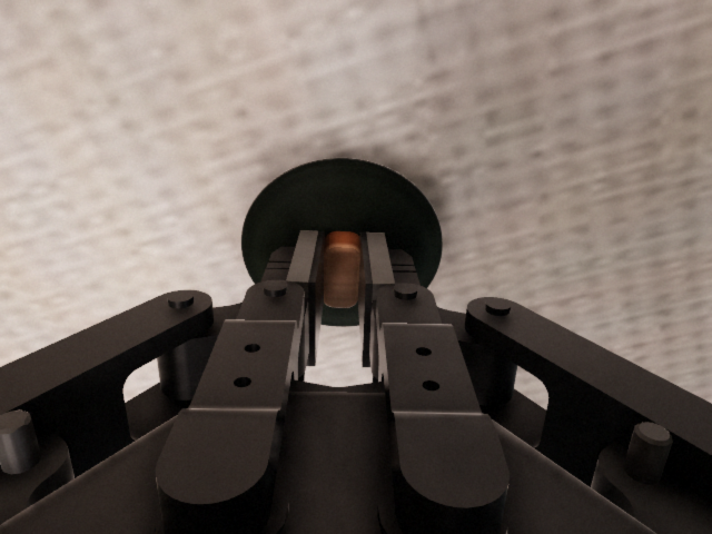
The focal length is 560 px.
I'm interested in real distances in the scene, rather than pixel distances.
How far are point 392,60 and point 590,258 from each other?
10.1 cm

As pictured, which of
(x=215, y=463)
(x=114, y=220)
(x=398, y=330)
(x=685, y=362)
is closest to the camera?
(x=215, y=463)

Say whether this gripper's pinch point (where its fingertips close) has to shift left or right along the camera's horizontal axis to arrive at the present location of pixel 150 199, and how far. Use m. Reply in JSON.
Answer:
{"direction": "left", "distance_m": 0.065}

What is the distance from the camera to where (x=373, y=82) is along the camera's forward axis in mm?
162

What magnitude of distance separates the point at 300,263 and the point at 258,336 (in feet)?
0.147

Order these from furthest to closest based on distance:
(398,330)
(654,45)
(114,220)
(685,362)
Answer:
1. (685,362)
2. (114,220)
3. (654,45)
4. (398,330)

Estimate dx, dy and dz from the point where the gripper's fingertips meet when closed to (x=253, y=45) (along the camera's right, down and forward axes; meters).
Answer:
(-0.025, -0.064, 0.001)

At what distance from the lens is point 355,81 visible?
16.2 centimetres

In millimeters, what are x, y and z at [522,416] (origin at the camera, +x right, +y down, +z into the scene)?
(33, 30, 112)

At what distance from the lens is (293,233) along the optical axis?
160 mm

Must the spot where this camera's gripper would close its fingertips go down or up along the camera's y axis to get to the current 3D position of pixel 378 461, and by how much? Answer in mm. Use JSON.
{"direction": "down", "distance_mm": 24}

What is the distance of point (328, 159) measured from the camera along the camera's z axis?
152 millimetres

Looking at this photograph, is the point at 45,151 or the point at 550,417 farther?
the point at 45,151

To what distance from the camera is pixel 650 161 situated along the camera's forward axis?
0.177m

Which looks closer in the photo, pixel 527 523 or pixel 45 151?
pixel 527 523

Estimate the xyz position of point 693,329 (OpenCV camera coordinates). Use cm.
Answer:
(13.4, 2.5, 22.1)

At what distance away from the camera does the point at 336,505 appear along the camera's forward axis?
6.6cm

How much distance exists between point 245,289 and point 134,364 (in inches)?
4.46

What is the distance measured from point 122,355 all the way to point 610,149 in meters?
0.153

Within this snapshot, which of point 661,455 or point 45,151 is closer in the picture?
point 661,455

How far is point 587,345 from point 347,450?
0.051 m

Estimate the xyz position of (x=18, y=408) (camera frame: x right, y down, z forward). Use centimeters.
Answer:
(-4.9, 2.0, 8.0)

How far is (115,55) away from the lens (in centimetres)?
15.8

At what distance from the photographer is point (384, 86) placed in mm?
163

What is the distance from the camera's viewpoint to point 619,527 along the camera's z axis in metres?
0.065

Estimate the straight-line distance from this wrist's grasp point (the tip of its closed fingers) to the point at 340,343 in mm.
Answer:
76
